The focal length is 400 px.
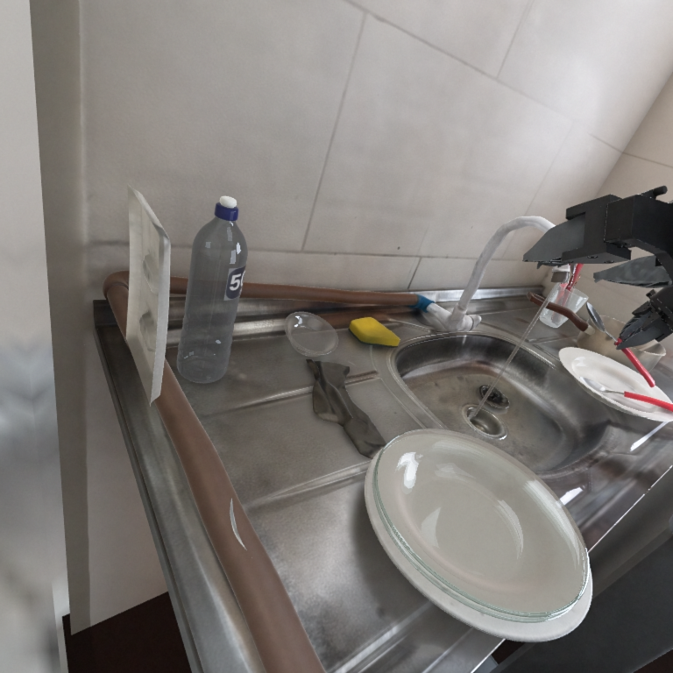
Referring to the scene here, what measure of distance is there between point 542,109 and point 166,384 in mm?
886

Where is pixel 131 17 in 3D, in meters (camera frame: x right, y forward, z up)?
(-0.204, 0.396, 0.316)

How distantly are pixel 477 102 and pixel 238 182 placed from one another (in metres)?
0.457

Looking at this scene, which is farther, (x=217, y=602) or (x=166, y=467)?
(x=166, y=467)

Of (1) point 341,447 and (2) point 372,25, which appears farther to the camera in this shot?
(2) point 372,25

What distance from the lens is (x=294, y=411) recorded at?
20.59 inches

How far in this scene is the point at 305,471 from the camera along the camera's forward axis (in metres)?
0.446

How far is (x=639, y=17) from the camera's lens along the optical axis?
2.648ft

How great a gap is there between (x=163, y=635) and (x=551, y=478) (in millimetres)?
1048

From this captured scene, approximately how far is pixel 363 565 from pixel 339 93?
1.916 ft

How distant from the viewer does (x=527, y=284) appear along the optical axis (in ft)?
4.055

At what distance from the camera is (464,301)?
80.1cm

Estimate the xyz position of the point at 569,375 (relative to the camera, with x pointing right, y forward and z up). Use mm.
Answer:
(509, 875, -85)

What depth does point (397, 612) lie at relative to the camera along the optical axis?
34.8 centimetres

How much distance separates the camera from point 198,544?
34.0 cm

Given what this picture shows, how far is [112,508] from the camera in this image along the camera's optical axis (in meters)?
0.794

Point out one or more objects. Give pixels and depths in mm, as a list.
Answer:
- white rectangular panel (150, 356): 297 mm
- brown pipe (256, 573): 222 mm
- clear plastic bottle (209, 276): 435 mm
- round plate (482, 541): 402 mm
- grey cloth (326, 406): 535 mm

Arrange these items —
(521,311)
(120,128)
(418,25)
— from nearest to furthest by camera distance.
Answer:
(120,128)
(418,25)
(521,311)
